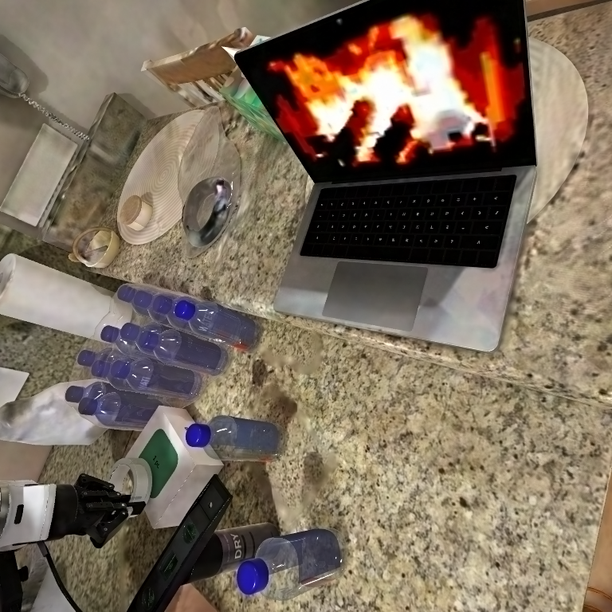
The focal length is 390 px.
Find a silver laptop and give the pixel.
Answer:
(421, 184)

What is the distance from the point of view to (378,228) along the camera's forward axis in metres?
0.52

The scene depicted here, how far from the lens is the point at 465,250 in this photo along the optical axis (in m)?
0.45

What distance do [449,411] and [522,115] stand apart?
0.36 meters

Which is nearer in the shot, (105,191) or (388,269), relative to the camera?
(388,269)

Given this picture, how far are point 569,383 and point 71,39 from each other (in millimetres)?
1297

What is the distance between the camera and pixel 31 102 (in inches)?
37.00

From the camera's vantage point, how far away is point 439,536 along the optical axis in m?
0.48

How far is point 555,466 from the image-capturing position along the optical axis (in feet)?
1.45

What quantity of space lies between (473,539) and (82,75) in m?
1.31

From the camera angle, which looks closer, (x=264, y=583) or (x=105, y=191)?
(x=264, y=583)

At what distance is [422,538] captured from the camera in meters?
0.49

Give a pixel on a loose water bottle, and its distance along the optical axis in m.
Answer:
(285,562), 0.436 m

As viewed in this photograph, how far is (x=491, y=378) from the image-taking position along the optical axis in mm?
508

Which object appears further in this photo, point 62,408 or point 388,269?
point 62,408

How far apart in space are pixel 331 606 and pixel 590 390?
1.422 ft

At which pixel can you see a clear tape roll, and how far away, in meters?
(142, 476), 0.679 meters

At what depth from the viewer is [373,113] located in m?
0.46

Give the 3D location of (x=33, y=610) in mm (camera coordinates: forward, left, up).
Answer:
(948, 663, -741)

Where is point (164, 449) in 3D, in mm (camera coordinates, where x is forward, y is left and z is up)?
(709, 257, -261)
